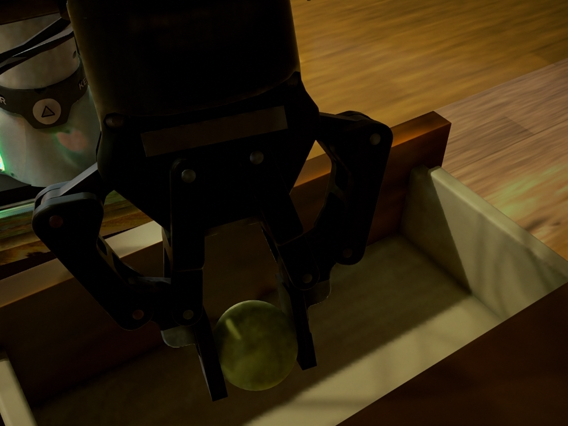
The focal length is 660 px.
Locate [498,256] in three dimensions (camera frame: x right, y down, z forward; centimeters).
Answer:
(13.8, 2.8, 42.3)

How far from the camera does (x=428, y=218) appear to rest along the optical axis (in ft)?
1.540

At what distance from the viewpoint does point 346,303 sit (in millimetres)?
450

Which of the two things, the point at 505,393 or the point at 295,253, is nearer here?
the point at 295,253

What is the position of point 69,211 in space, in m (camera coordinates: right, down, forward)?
(-0.074, -0.001, 0.227)

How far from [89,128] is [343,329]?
22.31 inches

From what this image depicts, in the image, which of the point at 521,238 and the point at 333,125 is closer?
the point at 333,125

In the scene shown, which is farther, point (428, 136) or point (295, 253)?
point (428, 136)

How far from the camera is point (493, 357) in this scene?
297 millimetres

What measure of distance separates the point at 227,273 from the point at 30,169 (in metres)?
0.547

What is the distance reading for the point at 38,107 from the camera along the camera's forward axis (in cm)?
80.8

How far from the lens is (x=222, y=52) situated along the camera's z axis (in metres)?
0.201

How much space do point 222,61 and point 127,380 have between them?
10.20 inches

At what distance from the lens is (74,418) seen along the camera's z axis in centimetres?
38.0

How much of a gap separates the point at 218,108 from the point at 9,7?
112 mm

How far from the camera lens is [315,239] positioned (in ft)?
0.897

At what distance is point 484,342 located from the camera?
0.303 meters
